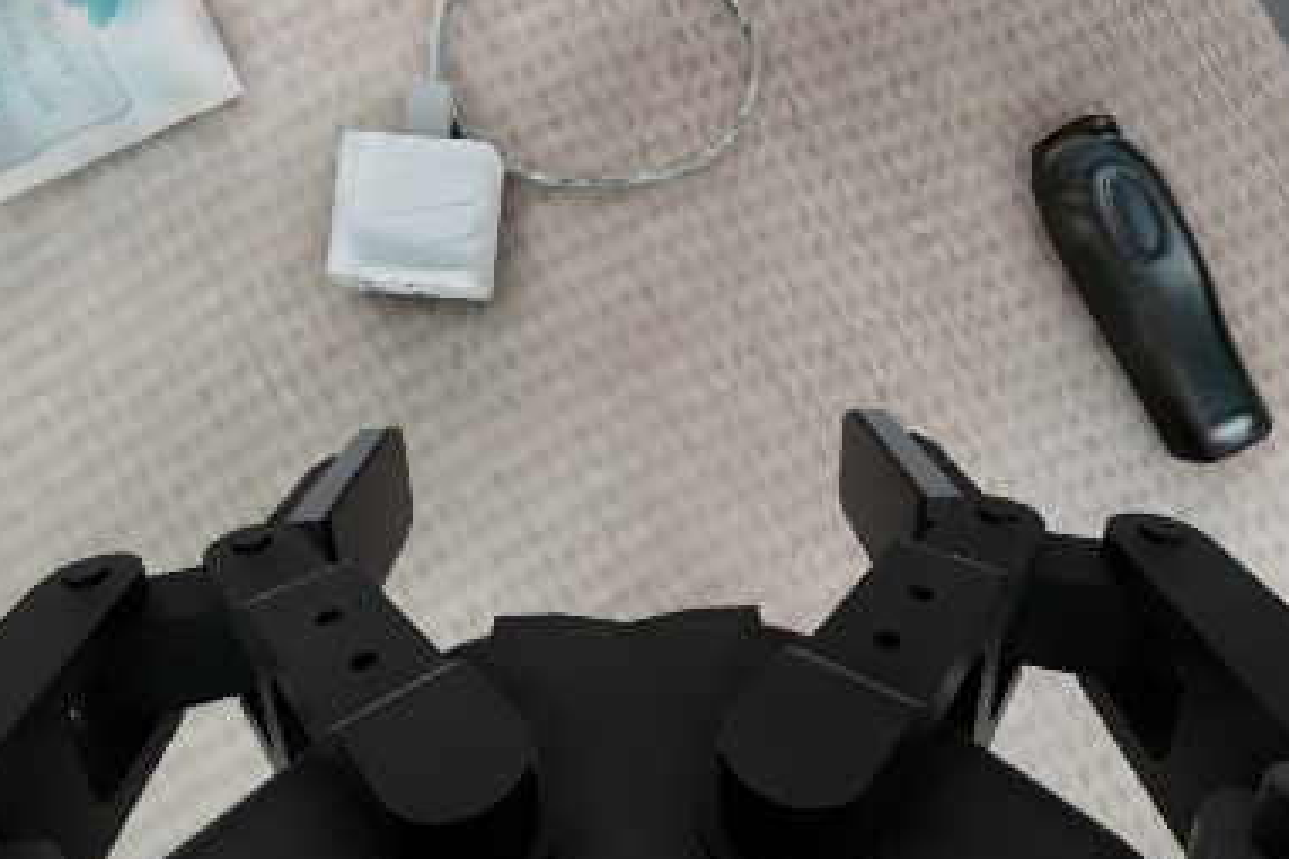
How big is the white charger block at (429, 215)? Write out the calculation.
Actual size ≈ 5.3 cm
Opposite edges: (334, 207), (496, 222)
Size in pixels = √((496 - 334)² + (222 - 207)²) = 163 px
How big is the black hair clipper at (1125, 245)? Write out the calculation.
Actual size ≈ 12.7 cm
Opposite edges: (1065, 125), (1231, 456)
Size in pixels = √((1231 - 1065)² + (456 - 125)²) = 370 px
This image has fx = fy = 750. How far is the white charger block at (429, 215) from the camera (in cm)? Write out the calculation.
Depth = focal length · actual size / size in pixels = 750 · 5.3 / 163 = 24.4 cm
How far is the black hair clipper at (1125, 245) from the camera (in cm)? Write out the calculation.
Depth = focal length · actual size / size in pixels = 750 · 12.7 / 370 = 25.7 cm
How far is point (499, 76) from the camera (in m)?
0.278
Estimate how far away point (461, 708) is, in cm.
6.2
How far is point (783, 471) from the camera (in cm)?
27.1
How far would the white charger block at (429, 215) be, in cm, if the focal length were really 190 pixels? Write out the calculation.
Depth = focal length · actual size / size in pixels = 190 · 5.3 / 163 = 6.2 cm
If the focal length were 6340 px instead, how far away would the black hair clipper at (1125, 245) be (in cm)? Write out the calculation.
Depth = focal length · actual size / size in pixels = 6340 · 12.7 / 370 = 217.6 cm
